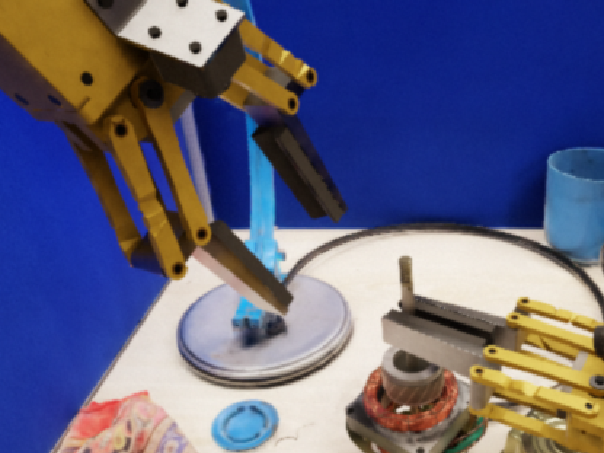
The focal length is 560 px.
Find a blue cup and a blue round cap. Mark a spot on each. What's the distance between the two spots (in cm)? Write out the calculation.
Blue cup: pixel (585, 185), depth ≈ 64.4 cm
Blue round cap: pixel (253, 430), depth ≈ 50.2 cm
Gap across the image ≈ 43.3 cm
Depth gap = 64.4 − 50.2 = 14.2 cm
Straight-line distance = √(gap across the image² + depth gap²) = √(43.3² + 14.2²) = 45.6 cm
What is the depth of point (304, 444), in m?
0.488
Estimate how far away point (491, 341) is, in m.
0.353
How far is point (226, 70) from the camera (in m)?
0.195
